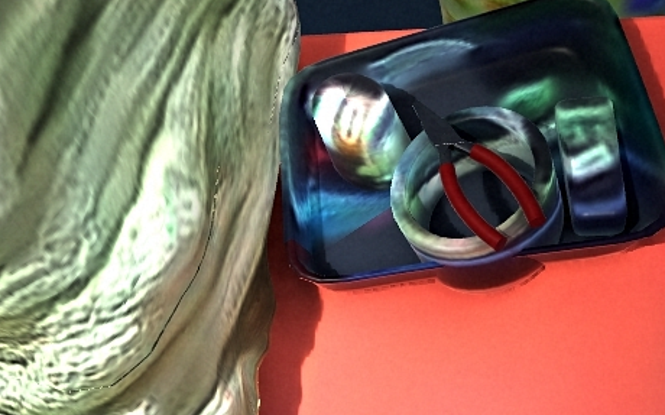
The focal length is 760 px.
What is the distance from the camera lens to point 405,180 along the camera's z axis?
0.455m

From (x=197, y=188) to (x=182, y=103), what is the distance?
0.053 meters

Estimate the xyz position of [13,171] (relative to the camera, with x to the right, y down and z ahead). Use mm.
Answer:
(-137, -16, 316)

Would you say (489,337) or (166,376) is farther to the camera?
(489,337)

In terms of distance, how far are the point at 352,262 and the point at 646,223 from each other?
17.2 centimetres

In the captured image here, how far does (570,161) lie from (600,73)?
0.249 ft

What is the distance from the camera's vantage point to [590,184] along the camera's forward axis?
0.460 metres

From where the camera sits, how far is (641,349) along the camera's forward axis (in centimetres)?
44.4

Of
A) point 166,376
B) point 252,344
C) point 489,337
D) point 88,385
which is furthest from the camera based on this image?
point 489,337

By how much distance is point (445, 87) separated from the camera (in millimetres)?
545

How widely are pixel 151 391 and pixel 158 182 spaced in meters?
0.107

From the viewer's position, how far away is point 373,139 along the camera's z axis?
0.488 m

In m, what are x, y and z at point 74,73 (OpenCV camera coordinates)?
(-0.125, -0.065, 0.361)

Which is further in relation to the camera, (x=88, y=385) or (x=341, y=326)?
(x=341, y=326)

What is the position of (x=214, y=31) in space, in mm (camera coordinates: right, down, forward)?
(-72, -108, 466)

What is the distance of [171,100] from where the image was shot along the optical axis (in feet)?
1.342

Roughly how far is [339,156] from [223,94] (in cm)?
9.1

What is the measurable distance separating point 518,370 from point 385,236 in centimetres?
11.6

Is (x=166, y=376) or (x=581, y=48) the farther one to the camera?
(x=581, y=48)

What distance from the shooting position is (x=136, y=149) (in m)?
0.376

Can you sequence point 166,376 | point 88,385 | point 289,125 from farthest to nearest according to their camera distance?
1. point 289,125
2. point 166,376
3. point 88,385

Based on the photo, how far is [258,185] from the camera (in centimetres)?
48.1

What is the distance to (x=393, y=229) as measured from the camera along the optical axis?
0.502 m
